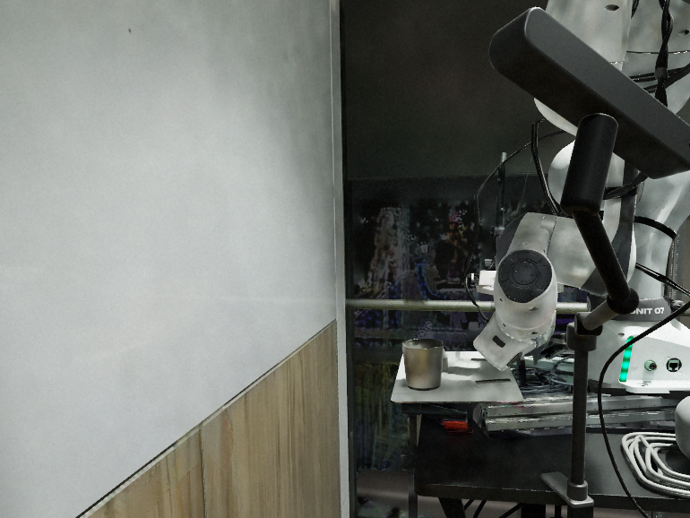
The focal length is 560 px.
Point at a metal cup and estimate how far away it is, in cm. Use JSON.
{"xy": [419, 372], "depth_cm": 89.0}
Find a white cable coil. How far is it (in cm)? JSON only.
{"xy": [688, 492], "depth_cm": 65.3}
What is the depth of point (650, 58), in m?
0.765
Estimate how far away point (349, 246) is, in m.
2.080
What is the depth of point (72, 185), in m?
0.617
